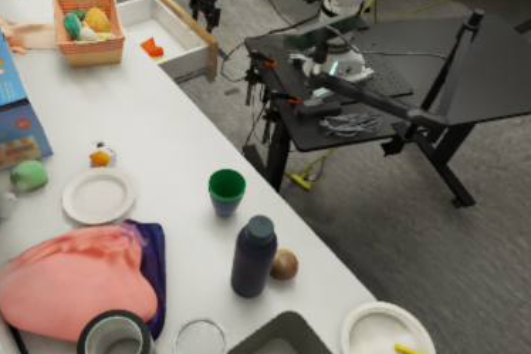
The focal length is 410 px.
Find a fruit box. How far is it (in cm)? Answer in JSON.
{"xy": [110, 54], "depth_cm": 117.4}
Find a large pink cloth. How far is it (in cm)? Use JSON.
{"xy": [77, 267], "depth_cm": 77.0}
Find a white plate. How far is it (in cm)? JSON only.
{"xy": [364, 353], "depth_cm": 76.2}
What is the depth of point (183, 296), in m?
0.802
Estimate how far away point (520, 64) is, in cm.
160.9
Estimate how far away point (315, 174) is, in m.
2.171
